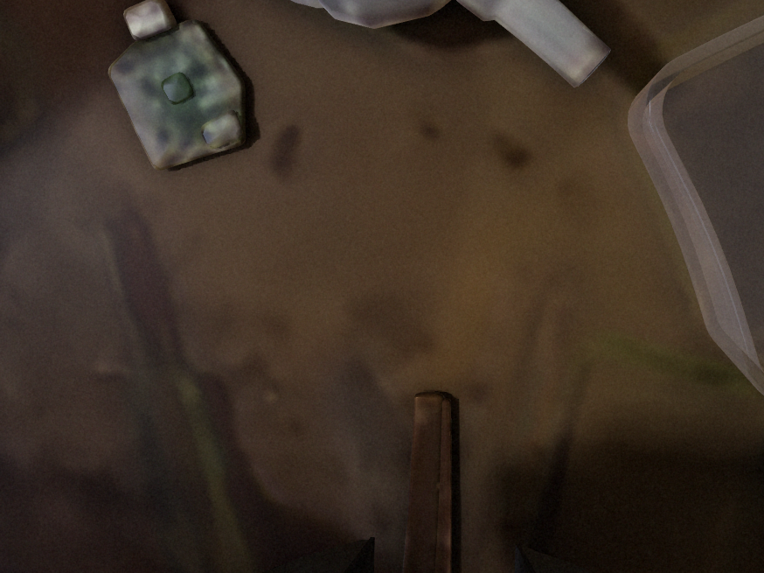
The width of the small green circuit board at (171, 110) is 2.1 centimetres.
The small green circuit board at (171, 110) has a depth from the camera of 12.9 centimetres.
